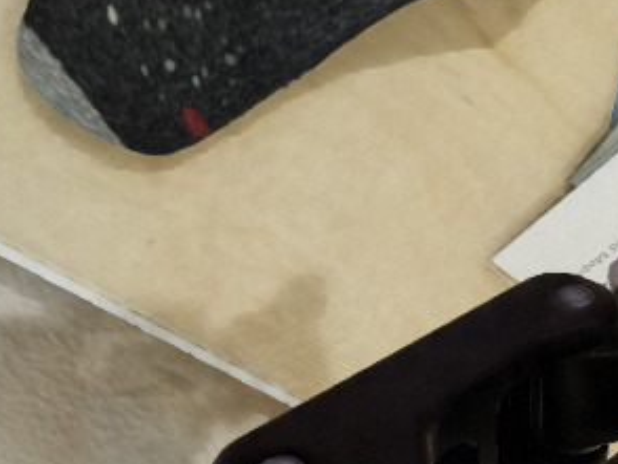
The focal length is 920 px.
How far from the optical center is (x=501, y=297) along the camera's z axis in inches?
4.65

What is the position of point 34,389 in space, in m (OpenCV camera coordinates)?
(-0.146, 0.086, 0.526)

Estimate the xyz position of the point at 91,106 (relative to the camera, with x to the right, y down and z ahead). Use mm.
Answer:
(-70, -41, 315)

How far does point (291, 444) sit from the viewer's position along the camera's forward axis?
0.095m

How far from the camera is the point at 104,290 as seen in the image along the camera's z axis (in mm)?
397

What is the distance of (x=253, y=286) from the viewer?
15.90 inches

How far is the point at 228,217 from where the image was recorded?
0.382 metres

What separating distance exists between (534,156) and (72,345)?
1.044ft

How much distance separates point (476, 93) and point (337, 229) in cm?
8.2

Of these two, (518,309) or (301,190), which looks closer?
(518,309)

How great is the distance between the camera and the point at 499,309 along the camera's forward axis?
0.378ft

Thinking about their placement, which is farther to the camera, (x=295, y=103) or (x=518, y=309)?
(x=295, y=103)

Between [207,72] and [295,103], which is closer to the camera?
[207,72]

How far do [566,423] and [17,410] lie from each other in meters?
0.435

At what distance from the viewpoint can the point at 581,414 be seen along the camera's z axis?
4.64 inches

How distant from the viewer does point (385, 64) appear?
0.349m

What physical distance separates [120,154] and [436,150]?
122mm
